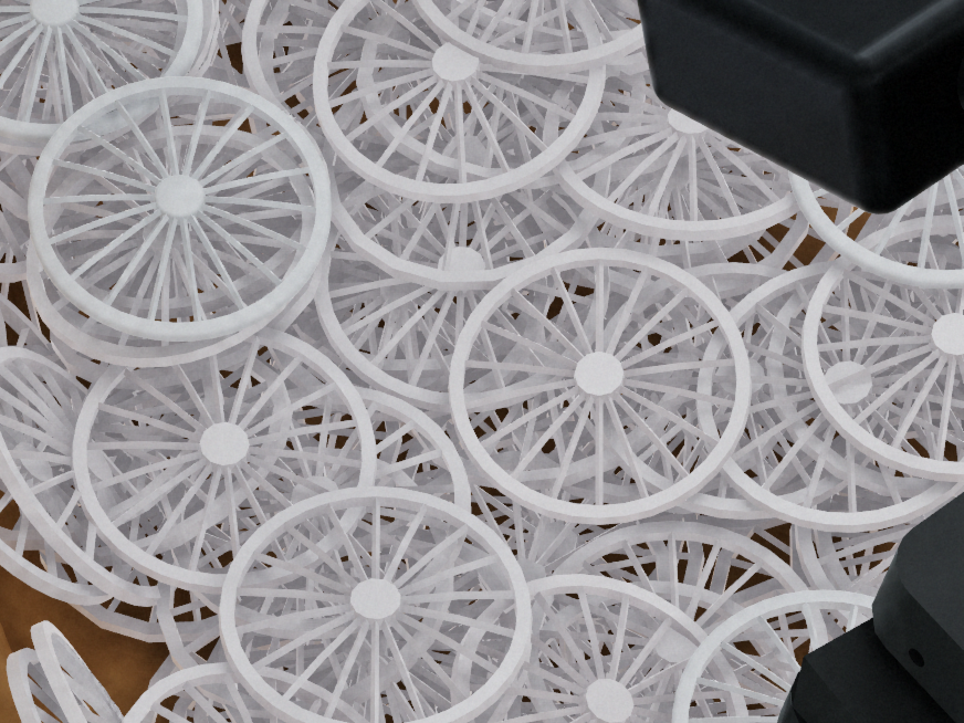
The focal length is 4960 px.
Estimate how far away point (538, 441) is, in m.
0.843
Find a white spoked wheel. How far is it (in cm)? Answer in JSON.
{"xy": [437, 50], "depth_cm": 87.1}
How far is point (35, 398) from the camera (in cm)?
84.5
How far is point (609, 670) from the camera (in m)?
0.836
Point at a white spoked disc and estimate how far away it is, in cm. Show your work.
Pixel: (367, 600)
Edge pixels: (218, 616), (531, 616)
Apparent span = 531 - 218 = 313 px
Real span ≈ 5.2 cm
Distance = focal length × real span / apparent span = 4960 × 5.2 / 313 = 82.4 cm
